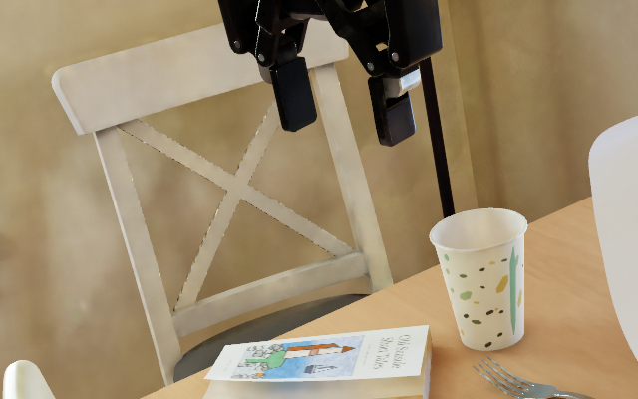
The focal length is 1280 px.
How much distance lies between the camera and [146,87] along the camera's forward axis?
179.6 centimetres

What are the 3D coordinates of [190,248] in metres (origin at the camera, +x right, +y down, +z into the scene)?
(-0.204, 0.079, 2.040)

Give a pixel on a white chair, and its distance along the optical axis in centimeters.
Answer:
(148, 77), 179.7 centimeters

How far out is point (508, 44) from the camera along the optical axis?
2069mm

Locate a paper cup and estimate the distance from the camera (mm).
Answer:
(478, 297), 1148 mm

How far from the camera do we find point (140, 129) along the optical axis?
1.800 metres

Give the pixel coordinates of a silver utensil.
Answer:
(530, 392)

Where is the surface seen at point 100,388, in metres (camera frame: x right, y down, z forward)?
(-0.345, 0.298, 2.018)

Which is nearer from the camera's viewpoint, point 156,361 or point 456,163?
point 156,361

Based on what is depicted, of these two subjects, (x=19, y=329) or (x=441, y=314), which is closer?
(x=441, y=314)

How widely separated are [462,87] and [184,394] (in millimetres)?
1156

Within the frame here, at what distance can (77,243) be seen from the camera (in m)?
1.937

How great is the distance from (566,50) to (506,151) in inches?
11.03

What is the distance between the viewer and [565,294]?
49.16 inches

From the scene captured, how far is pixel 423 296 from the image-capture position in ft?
4.266

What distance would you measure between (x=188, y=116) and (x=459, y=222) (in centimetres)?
86.2

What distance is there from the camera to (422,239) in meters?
2.276

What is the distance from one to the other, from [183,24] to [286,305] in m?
0.519

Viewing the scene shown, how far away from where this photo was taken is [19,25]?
1.810 meters

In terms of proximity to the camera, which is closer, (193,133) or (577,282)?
(577,282)
